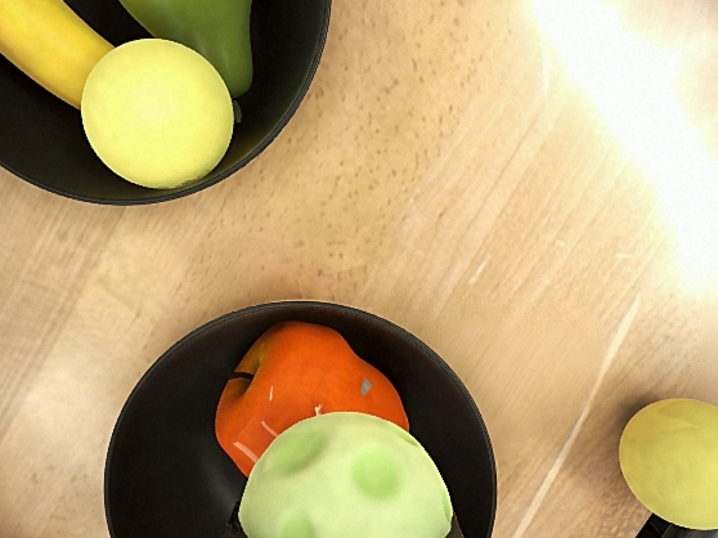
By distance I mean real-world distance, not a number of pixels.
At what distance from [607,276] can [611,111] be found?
8.4 centimetres

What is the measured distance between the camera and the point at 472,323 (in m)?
0.301

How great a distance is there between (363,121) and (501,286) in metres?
0.111

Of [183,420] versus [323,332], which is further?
[183,420]

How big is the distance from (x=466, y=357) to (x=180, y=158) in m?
0.178

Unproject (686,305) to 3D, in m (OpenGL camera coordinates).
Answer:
(0.171, -0.019, -0.301)

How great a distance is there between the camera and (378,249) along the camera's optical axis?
0.295 m

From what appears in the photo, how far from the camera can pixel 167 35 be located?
9.43 inches

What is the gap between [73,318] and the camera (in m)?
0.297

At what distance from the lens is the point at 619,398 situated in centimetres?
30.7

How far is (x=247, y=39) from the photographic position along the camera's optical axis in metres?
0.255

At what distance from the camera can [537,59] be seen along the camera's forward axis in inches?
11.19

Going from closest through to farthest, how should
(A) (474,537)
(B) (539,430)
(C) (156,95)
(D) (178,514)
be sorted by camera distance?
(C) (156,95), (A) (474,537), (D) (178,514), (B) (539,430)

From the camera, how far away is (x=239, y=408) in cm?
23.5

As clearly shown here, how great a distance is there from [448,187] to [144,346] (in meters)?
0.182

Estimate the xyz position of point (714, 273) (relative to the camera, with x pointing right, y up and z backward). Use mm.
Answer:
(184, -2, -299)

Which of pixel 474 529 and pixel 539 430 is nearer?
pixel 474 529
